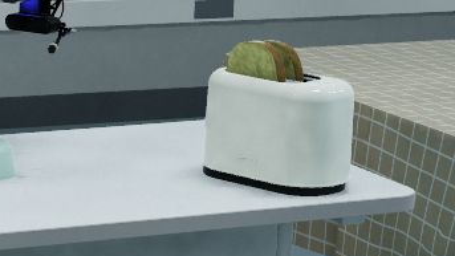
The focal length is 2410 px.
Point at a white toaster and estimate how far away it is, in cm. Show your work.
Position in the image: (313, 157)
Opposite edges: (205, 128), (351, 137)
Size in the image = sqrt((351 - 205)^2 + (137 - 128)^2) = 146 px
Real size: about 22.5 cm
Distance from the camera = focal length * real size / size in the image = 2410 * 22.5 / 146 = 371.4 cm
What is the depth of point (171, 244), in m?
3.732
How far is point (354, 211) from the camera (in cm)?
356.9
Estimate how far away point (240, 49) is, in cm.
363.7
